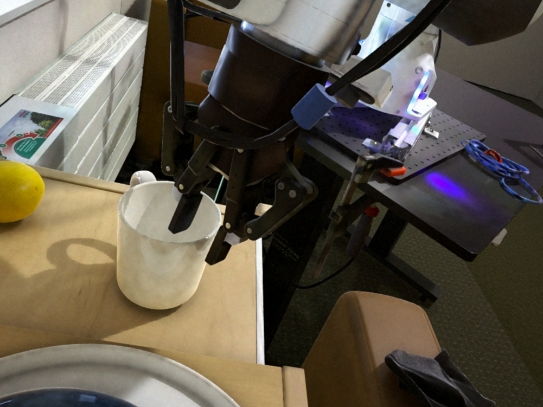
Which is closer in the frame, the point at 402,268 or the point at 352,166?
the point at 352,166

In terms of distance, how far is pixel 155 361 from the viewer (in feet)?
1.050

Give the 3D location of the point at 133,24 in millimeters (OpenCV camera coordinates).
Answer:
(-444, -579, 1409)

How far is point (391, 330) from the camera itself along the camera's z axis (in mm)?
483

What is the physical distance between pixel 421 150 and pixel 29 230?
0.653m

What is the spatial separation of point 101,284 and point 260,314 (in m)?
0.162

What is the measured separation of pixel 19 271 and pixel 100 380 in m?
0.172

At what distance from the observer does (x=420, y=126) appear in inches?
31.23

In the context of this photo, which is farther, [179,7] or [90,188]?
[90,188]

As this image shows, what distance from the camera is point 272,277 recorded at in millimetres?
986

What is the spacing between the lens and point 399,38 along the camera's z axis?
0.256 meters

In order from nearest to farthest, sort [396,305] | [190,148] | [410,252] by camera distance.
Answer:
[190,148], [396,305], [410,252]

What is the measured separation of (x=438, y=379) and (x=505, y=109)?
116.6 cm

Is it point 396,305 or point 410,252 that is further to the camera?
point 410,252

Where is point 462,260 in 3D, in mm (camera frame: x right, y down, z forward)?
(852, 254, 1964)

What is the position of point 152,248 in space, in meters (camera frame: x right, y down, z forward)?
(-0.098, 0.037, 0.361)

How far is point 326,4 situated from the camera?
0.807 ft

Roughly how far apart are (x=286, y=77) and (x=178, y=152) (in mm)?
131

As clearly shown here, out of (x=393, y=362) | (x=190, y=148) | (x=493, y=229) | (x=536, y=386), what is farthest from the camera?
(x=536, y=386)

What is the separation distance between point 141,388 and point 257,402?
0.287 ft

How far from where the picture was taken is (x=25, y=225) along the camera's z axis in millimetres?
463

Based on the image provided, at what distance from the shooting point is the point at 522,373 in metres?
1.494

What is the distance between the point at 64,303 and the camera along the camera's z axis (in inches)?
15.78
